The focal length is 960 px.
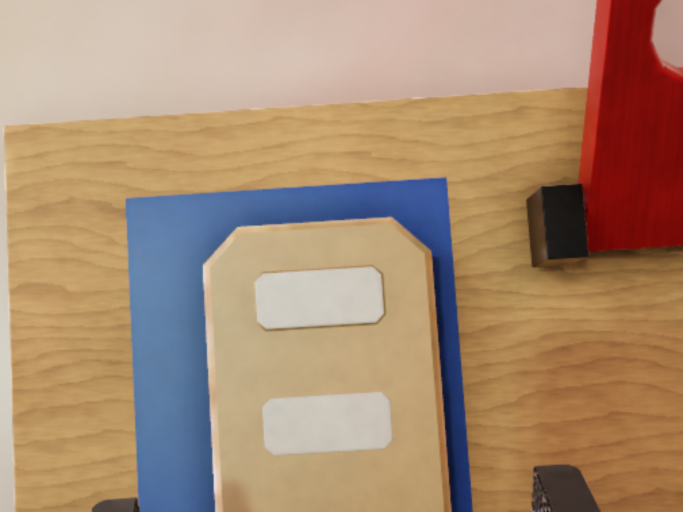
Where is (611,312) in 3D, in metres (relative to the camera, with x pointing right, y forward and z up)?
(0.069, 0.247, -0.015)

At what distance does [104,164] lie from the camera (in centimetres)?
24.9

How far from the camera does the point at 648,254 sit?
0.249 metres

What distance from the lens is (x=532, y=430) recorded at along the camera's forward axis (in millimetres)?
243

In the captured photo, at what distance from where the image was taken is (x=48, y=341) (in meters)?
0.243

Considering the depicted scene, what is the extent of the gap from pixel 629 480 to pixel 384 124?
110mm

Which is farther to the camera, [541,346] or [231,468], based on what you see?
[541,346]

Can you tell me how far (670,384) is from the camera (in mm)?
245

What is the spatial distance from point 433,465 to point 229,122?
4.03 inches

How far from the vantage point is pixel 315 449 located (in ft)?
0.739

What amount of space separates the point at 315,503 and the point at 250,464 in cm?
1.8

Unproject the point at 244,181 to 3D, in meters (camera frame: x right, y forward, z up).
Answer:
(-0.025, 0.250, 0.019)

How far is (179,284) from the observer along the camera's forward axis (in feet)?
0.807

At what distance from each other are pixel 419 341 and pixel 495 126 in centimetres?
6.3

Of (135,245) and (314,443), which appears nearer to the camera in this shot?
(314,443)

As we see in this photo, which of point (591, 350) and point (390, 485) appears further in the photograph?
point (591, 350)

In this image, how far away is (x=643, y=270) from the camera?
249mm
